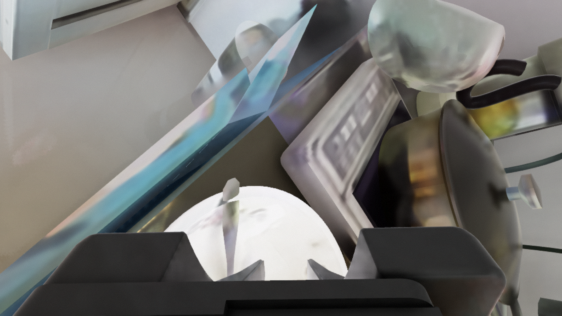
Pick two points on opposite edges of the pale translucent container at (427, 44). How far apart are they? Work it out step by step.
Physical size ≈ 20.6 cm
Opposite edges: (367, 30), (495, 61)
Apparent size = √((495 - 367)² + (61 - 30)²) = 132 px
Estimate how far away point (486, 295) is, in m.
0.04
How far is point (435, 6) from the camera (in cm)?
38.2
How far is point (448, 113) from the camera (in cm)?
34.9
